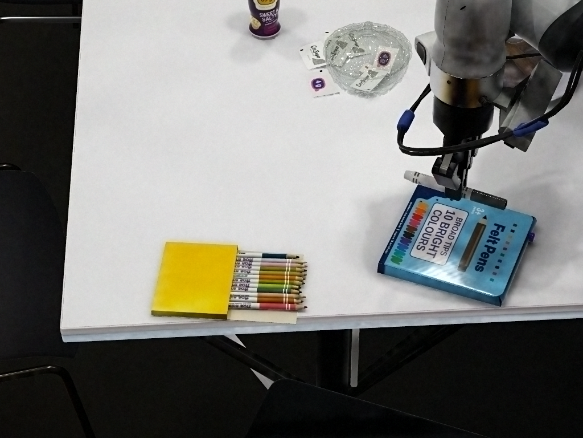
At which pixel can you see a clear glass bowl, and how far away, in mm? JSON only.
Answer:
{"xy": [348, 83], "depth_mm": 2189}

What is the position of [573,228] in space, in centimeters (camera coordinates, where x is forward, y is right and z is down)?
(203.7, 37.7, 1.3)

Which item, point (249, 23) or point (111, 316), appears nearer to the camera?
point (111, 316)

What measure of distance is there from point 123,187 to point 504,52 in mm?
591

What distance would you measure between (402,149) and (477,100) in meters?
0.117

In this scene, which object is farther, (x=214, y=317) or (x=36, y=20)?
(x=36, y=20)

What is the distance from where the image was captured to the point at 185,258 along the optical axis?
6.532 feet

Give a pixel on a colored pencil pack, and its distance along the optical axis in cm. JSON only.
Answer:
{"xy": [206, 269], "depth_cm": 197.7}

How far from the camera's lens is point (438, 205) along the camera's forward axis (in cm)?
204.3

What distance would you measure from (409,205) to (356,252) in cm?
10.2

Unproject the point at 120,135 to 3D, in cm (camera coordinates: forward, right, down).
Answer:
(217.5, -24.4, -11.9)

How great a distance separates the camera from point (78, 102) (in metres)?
2.225

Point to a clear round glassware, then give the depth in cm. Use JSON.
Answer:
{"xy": [373, 55], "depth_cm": 218.0}

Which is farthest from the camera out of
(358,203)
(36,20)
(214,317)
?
(36,20)

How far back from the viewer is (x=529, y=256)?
2.003 metres

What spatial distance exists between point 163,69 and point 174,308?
1.583 feet

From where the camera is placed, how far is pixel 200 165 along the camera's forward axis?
213.0cm

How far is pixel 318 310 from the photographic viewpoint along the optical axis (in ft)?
6.364

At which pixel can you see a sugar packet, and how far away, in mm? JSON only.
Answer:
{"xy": [320, 86], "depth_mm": 2243}

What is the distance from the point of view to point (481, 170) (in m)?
2.117

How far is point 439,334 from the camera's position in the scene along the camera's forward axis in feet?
9.297

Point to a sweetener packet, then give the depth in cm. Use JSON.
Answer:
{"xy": [317, 59], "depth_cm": 228.3}
